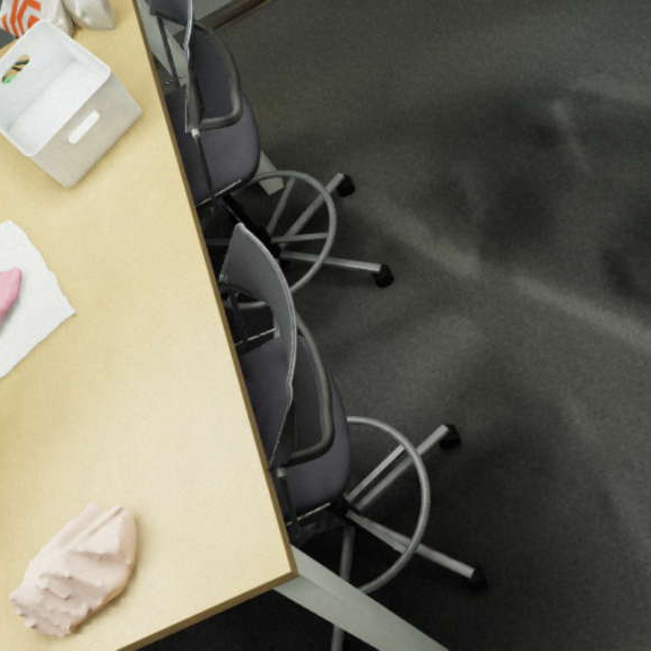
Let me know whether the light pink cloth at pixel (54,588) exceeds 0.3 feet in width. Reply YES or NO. YES
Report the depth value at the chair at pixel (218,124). 8.7 feet
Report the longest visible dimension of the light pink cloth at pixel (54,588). 0.9 feet
